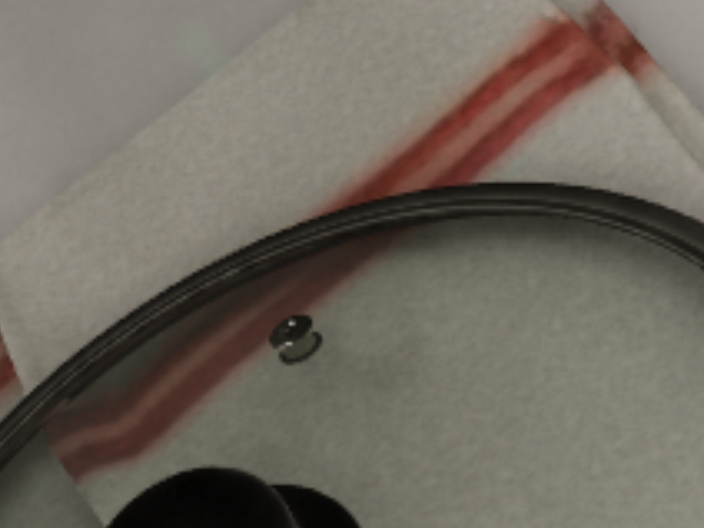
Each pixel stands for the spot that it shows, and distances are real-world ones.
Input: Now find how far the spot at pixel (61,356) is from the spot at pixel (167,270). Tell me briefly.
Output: About 3.1 cm.
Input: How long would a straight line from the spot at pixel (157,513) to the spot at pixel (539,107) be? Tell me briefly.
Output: Roughly 15.4 cm in a straight line.
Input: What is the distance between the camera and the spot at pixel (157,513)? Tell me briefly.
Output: 57.7 cm, roughly.
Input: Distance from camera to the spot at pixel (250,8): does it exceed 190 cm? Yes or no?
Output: no
